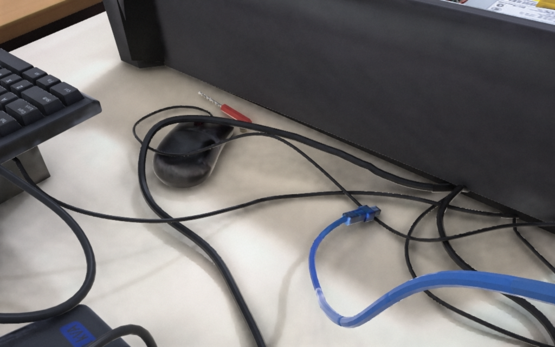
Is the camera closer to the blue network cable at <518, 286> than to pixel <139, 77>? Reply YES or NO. YES
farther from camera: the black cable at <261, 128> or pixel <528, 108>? Looks like the black cable at <261, 128>.
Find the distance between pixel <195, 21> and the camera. 659 millimeters, roughly.
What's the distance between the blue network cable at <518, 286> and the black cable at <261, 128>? ~432 millimeters
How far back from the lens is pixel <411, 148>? The depth is 532 millimeters.
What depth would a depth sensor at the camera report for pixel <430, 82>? Roughly 476 millimeters from the viewpoint.
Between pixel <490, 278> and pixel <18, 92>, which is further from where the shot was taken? Pixel <18, 92> is further away.
